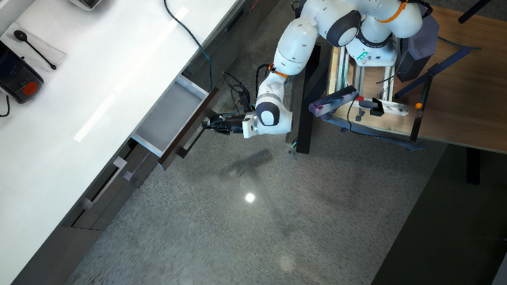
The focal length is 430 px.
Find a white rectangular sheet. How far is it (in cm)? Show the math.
Pixel: (26, 52)
Opposite edges: (4, 32), (57, 64)
Apparent size = √((57 − 4)² + (64 − 32)²) = 62 px
Physical size ≈ 22.1 cm
Distance = focal length × physical size / apparent size = 430 × 22.1 / 62 = 153.3 cm
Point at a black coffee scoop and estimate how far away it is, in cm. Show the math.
Pixel: (21, 37)
Opposite edges: (15, 30), (54, 69)
Apparent size = √((54 − 15)² + (69 − 30)²) = 55 px
Physical size ≈ 19.9 cm
Distance = focal length × physical size / apparent size = 430 × 19.9 / 55 = 155.6 cm
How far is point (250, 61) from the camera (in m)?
2.58
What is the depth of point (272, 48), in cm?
261.4
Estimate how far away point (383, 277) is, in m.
2.39
